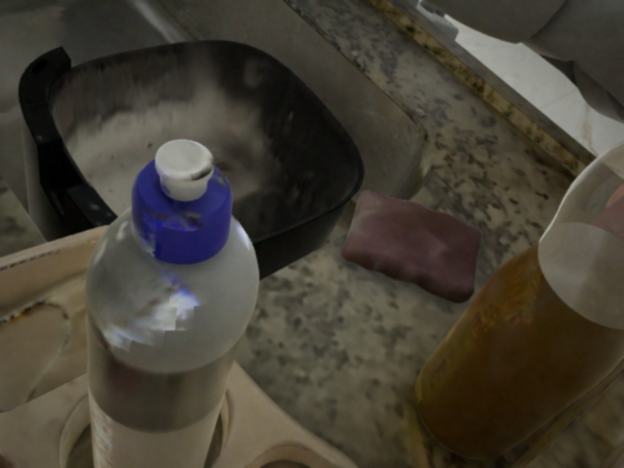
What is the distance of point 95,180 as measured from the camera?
63.1 cm

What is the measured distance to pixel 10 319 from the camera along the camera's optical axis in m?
0.370

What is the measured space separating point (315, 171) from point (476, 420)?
33.0 cm

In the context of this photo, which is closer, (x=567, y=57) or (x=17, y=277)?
(x=17, y=277)

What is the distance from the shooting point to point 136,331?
0.636 feet

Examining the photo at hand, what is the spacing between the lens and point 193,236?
17.8 cm

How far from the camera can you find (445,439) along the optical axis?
0.375 meters

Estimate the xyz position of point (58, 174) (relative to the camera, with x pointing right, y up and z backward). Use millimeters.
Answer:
(-193, 46, -500)

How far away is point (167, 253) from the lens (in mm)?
183

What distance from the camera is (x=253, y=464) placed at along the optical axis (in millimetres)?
333

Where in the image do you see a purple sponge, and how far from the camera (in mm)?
(412, 257), 448 mm

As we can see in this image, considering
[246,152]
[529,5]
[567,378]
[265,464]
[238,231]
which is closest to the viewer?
[238,231]

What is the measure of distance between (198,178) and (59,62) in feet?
1.355

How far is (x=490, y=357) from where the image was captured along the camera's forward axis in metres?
0.316

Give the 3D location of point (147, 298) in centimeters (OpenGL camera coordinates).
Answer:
(-4.7, -1.9, -18.9)

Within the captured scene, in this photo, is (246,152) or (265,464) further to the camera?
(246,152)

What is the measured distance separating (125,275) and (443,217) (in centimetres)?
32.8

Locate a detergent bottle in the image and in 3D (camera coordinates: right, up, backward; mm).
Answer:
(162,311), at (-43, -22, -190)

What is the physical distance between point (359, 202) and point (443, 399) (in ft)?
0.541
